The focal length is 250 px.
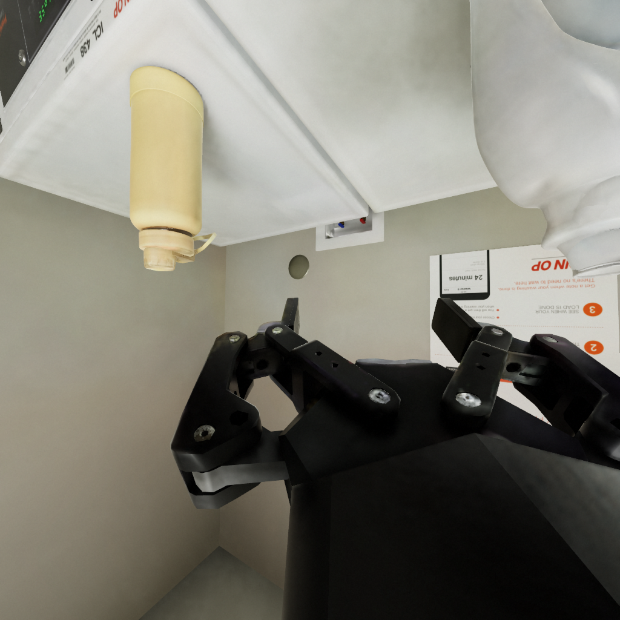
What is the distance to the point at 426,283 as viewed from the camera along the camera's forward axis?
81.3 cm

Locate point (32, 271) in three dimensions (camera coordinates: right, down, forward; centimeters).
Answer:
(-79.0, -10.9, 71.5)

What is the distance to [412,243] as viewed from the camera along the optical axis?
839 mm

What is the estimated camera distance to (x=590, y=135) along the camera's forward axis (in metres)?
0.14

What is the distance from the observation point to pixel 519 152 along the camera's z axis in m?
0.16

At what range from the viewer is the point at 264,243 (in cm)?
116.9

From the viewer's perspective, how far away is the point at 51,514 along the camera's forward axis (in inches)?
29.21

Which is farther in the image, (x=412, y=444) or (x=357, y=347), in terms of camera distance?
(x=357, y=347)

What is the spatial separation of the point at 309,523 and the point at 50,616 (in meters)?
1.34

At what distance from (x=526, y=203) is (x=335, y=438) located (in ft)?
0.74

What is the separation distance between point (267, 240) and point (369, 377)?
115.6cm

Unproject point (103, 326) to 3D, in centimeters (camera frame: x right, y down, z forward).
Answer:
(-70.2, 5.5, 85.5)

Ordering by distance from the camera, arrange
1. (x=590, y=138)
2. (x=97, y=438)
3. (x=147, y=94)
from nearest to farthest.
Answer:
1. (x=590, y=138)
2. (x=147, y=94)
3. (x=97, y=438)

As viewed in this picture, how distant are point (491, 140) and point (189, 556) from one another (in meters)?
1.66

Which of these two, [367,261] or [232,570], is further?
[232,570]

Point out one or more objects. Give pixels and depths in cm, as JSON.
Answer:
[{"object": "yellow water bottle", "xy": [168, 100], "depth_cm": 32.9}]

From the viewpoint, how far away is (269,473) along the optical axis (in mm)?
72

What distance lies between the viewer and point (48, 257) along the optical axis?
0.74 metres
